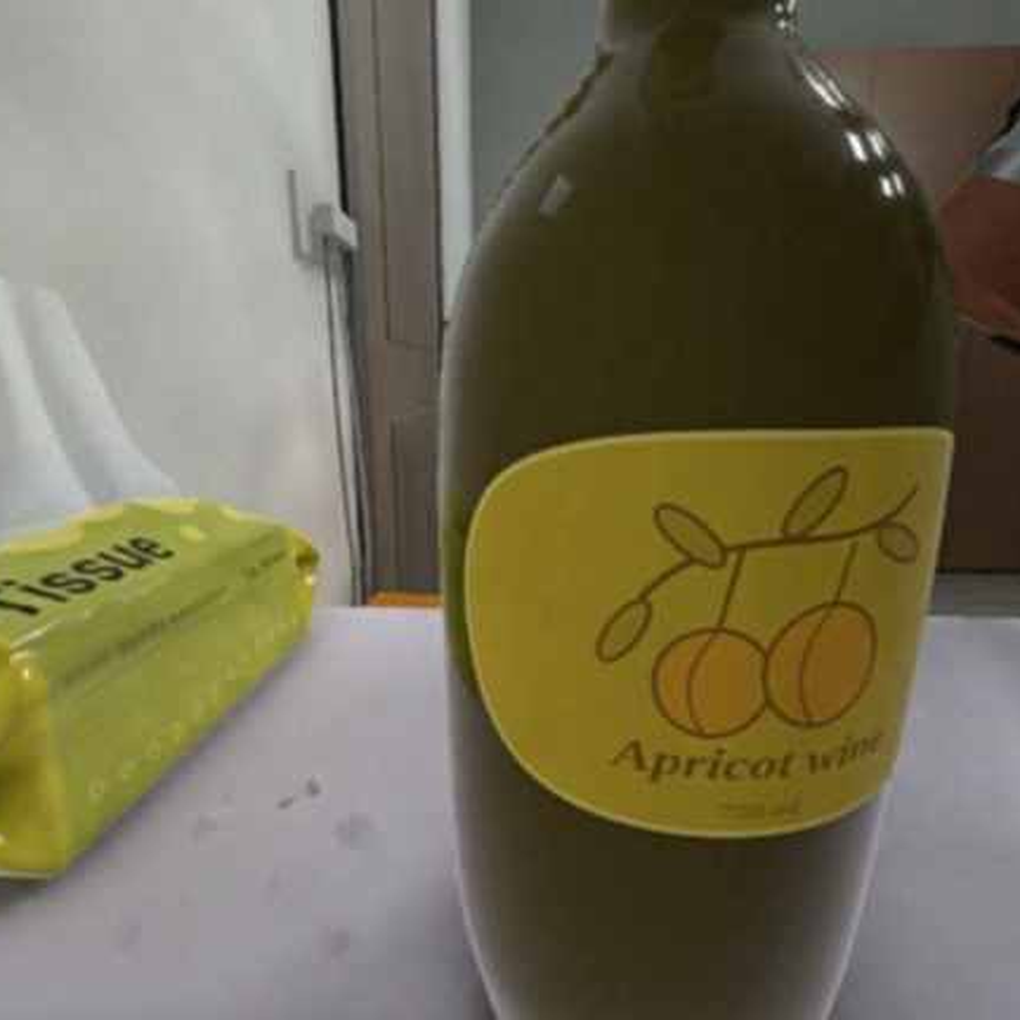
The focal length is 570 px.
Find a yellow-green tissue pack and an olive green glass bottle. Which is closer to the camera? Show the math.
Yellow-green tissue pack: pixel (27, 674), depth ≈ 14.1 cm
Olive green glass bottle: pixel (692, 223), depth ≈ 6.4 cm
Compare the depths: 6.4 < 14.1
Answer: olive green glass bottle
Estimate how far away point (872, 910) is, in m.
0.14
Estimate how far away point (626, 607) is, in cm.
7.1
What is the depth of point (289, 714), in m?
0.23
